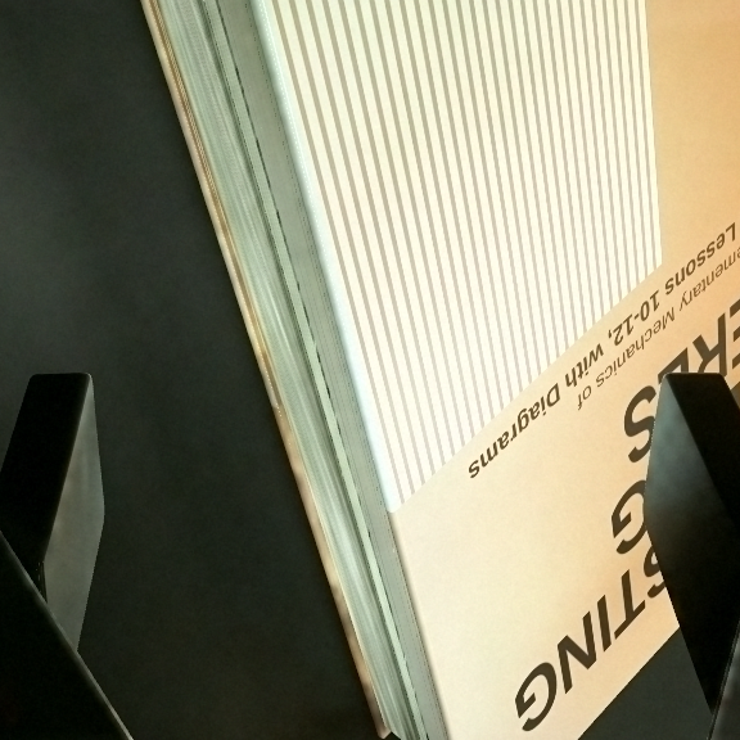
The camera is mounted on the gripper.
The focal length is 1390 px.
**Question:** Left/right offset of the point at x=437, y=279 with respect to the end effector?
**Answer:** Right by 0.016 m

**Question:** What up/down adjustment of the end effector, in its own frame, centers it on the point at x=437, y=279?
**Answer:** Down by 0.018 m

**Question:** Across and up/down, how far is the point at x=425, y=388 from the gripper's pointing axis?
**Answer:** Right by 0.015 m, then down by 0.040 m

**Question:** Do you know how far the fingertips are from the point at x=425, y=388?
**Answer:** ~0.087 m

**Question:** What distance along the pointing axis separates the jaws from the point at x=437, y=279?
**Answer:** ~0.077 m

